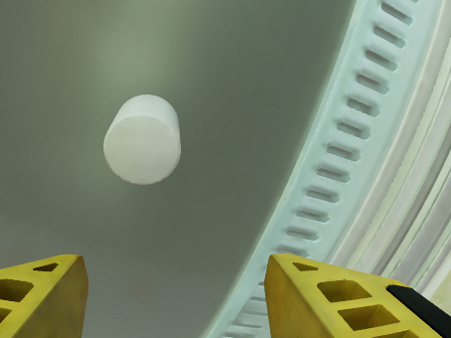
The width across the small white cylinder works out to 0.9 inches.
